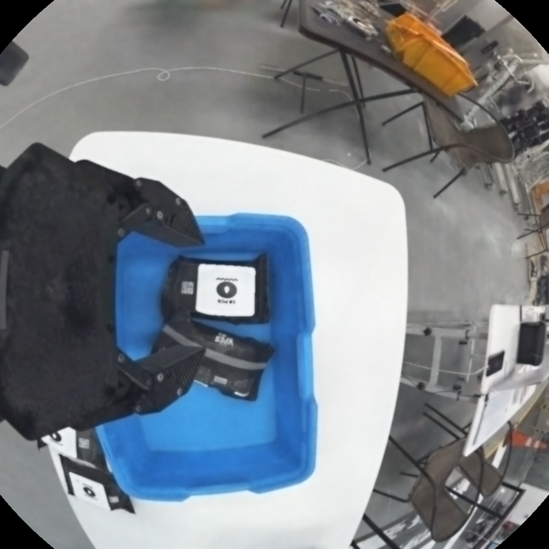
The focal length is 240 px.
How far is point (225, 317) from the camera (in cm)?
26.3
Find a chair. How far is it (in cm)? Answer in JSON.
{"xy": [429, 488], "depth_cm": 85.2}
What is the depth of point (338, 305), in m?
0.339
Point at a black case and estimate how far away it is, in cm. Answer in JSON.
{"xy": [532, 346], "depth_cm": 59.1}
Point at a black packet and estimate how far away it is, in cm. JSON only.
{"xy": [225, 281], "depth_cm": 26.0}
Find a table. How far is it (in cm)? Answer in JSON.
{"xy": [499, 337], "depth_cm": 59.2}
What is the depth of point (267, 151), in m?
0.331
